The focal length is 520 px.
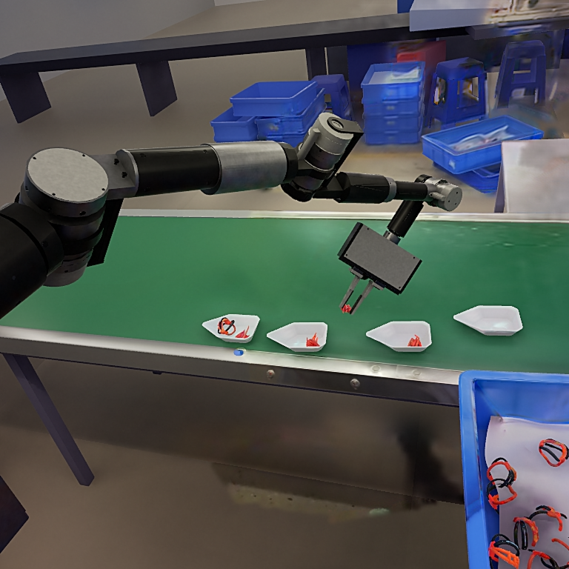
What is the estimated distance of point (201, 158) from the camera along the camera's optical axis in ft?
2.102

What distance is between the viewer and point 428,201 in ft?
3.418

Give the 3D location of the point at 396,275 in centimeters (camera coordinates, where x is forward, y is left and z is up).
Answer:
(108.6, -23.3, 1.8)

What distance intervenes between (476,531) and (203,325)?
2.439ft

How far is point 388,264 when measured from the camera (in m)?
1.082

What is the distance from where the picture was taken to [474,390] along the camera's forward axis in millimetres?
867

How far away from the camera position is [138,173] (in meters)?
0.584

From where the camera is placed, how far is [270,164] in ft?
2.335

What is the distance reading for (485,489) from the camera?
2.669ft

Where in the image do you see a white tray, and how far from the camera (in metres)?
(384, 333), 1.129 metres

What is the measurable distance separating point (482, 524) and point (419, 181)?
65.6cm

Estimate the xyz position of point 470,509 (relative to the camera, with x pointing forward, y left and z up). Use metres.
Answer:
(0.674, -0.241, -0.291)

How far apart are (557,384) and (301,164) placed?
531 millimetres

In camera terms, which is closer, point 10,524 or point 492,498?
point 10,524

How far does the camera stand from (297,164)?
0.751 meters

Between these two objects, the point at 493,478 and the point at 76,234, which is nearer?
the point at 76,234

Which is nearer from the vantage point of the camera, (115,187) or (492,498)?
(115,187)

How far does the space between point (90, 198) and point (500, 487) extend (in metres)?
0.707
